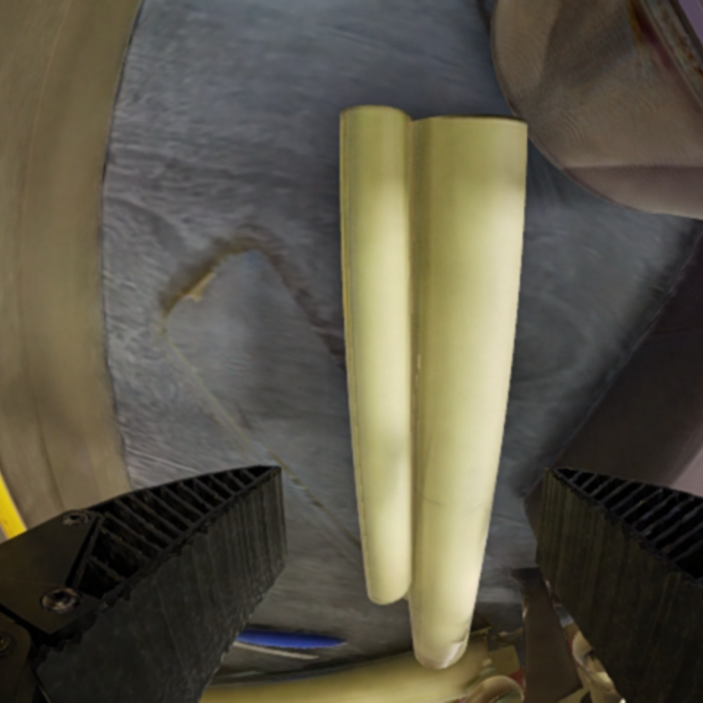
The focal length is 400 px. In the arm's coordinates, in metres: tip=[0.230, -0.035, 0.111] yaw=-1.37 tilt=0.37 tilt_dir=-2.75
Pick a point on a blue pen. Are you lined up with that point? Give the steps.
Blue pen: pixel (281, 636)
Going straight down, the gripper lands at: (407, 465)
Error right in the image ≈ -0.068 m
Error up in the image ≈ -0.134 m
Image right, in the arm's axes = (cos(yaw), sin(yaw)) = (cos(-1.37), sin(-1.37)) = (0.199, -0.980)
Image up, in the arm's axes = (-sin(yaw), cos(yaw)) = (0.980, 0.199)
Move = error right · image right + error up · image up = -0.068 · (0.199, -0.980) + (-0.134) · (0.980, 0.199) = (-0.145, 0.040) m
Goal = tip + move = (0.230, -0.035) + (-0.145, 0.040) = (0.085, 0.005) m
Length of the move = √((-0.145)² + 0.040²) = 0.150 m
Lined up (within 0.02 m)? 0.150 ≥ 0.02, so no
